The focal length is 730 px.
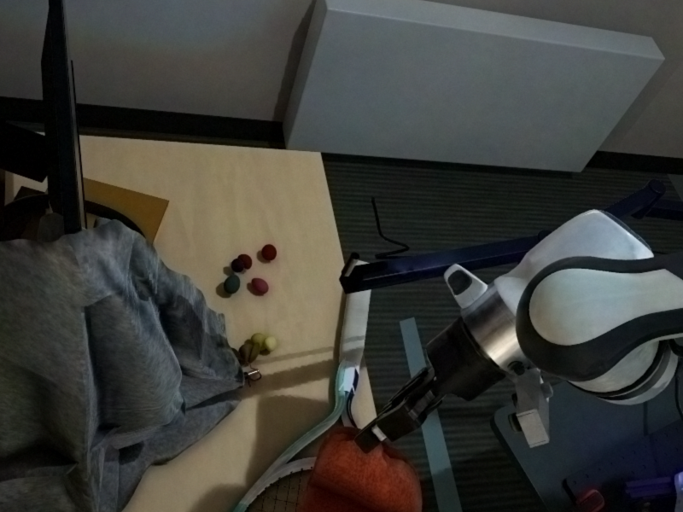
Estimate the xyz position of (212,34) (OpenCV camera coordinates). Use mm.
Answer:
(-356, -611, 2038)

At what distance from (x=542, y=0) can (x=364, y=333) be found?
4.737 feet

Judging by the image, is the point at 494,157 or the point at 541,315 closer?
the point at 541,315

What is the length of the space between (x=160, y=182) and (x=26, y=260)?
0.678m

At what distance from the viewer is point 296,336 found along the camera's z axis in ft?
3.596

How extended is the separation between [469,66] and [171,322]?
1.606 meters

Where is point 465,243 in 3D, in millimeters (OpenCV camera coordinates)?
(403, -40, 2360)

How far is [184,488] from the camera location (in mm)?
921

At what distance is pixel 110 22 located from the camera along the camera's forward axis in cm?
196.0

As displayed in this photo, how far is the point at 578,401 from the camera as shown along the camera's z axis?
3.787ft

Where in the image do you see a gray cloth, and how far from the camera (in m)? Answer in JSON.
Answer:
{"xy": [131, 375], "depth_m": 0.667}

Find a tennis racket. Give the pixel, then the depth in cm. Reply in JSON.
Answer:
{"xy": [354, 318], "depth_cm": 110.8}

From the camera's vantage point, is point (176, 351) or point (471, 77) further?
point (471, 77)

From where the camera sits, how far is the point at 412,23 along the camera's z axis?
1.976 m

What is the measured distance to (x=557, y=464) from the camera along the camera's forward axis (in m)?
1.076

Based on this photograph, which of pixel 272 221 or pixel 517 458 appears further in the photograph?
pixel 272 221

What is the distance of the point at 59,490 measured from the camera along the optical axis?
792 mm

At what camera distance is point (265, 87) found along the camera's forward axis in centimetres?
221.9

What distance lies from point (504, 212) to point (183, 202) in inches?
60.74
